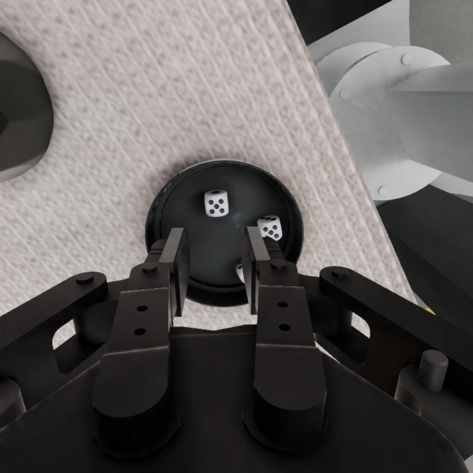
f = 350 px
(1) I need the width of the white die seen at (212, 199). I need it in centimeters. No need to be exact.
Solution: 1 centimeter.
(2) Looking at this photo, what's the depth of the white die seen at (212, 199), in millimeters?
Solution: 177 millimeters.
